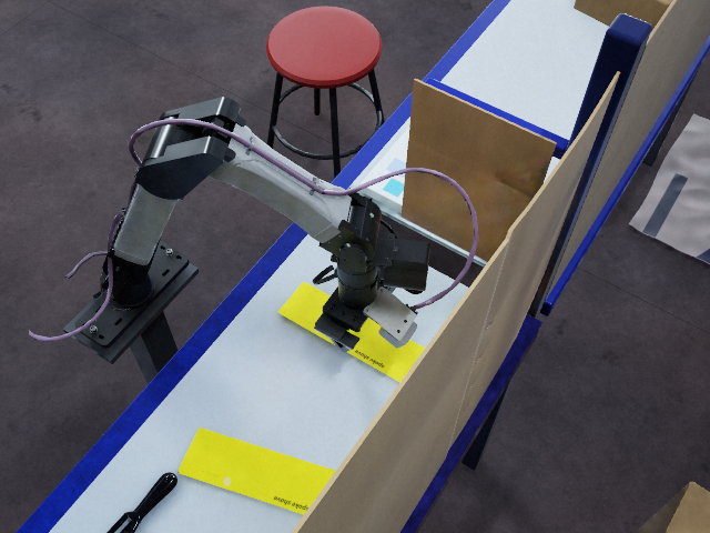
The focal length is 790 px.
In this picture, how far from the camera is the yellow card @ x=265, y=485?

Close to 112.1 centimetres.

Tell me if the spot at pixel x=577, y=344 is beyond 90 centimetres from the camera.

Yes

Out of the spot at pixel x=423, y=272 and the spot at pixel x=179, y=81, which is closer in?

It's the spot at pixel x=423, y=272.

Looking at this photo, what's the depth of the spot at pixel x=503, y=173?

Roughly 107.3 centimetres from the viewpoint.

